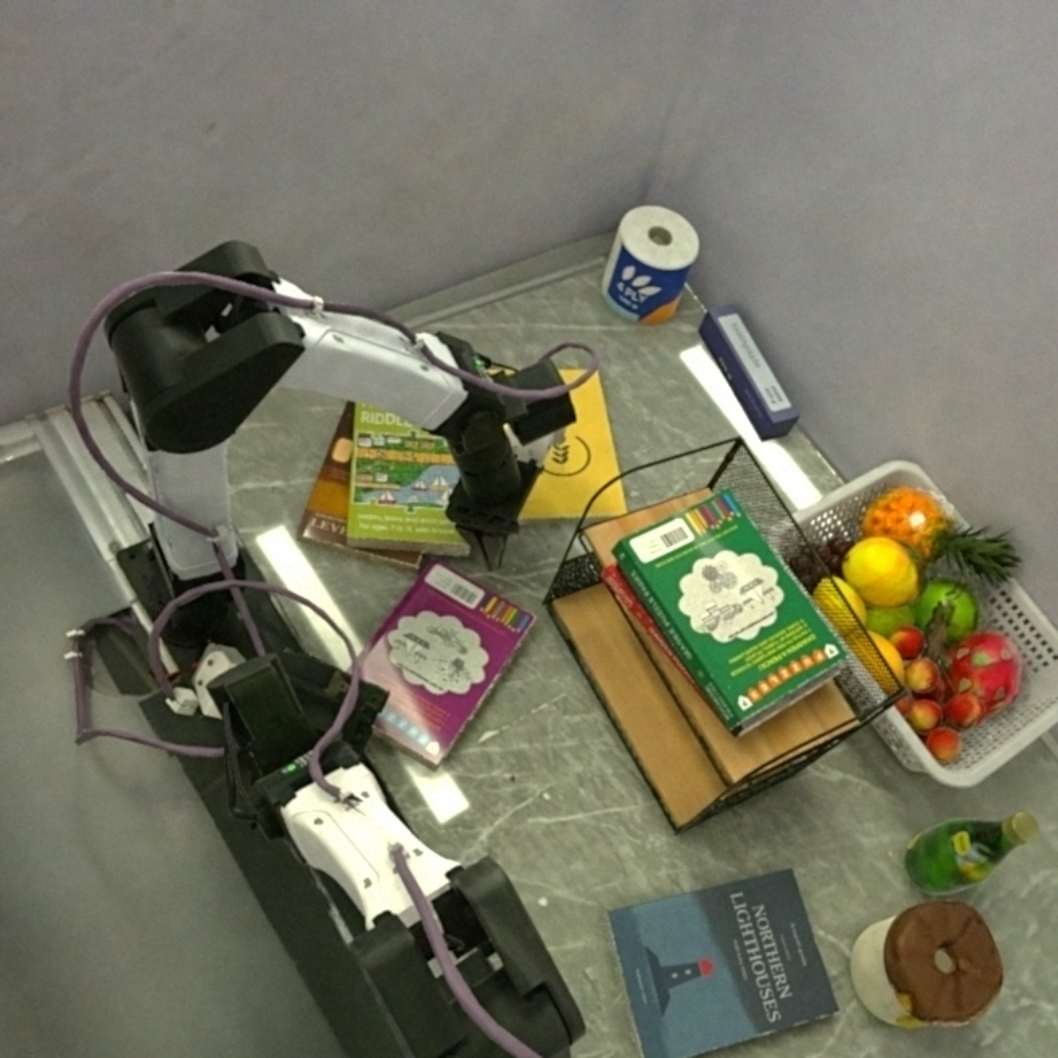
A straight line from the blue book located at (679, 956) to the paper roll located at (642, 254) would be 0.83m long.
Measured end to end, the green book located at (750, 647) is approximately 0.20m.
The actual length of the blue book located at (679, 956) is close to 0.21m.
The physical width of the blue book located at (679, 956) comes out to 0.15m.
